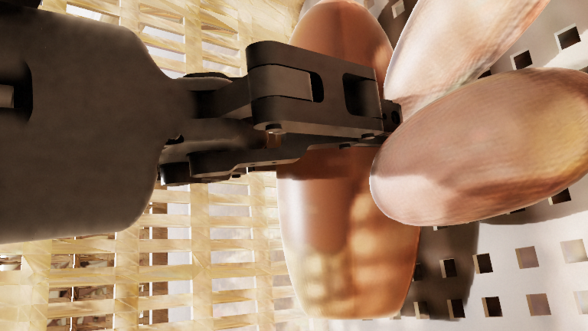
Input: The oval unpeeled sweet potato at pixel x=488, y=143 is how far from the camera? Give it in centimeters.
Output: About 15.6 centimeters.
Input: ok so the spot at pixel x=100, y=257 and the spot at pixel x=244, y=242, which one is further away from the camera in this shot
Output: The spot at pixel x=100, y=257.
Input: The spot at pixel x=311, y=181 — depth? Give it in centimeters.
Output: About 21.4 centimeters.
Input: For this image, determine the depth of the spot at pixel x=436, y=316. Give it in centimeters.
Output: About 21.6 centimeters.
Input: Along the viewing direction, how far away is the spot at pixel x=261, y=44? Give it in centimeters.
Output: About 12.6 centimeters.
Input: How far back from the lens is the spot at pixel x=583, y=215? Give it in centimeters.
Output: About 16.7 centimeters.
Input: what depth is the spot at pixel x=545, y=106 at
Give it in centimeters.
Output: About 14.7 centimeters.
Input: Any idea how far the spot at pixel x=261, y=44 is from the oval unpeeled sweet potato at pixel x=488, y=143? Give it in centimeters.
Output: About 8.9 centimeters.
